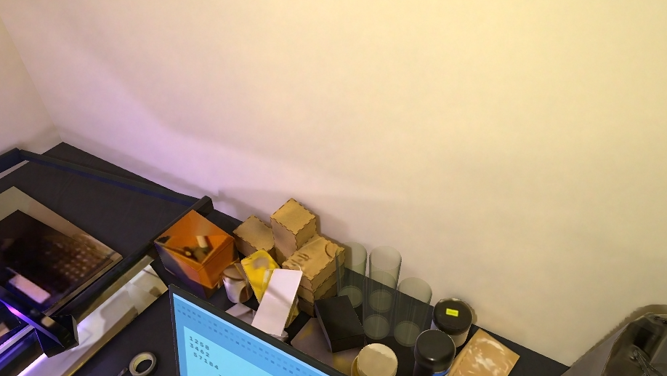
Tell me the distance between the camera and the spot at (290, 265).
It's about 35.8 inches away.
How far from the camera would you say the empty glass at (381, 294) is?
It's about 35.2 inches away.
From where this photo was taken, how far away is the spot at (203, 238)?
38.8 inches.
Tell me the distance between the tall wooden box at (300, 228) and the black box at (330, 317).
That's roughly 7.2 inches.
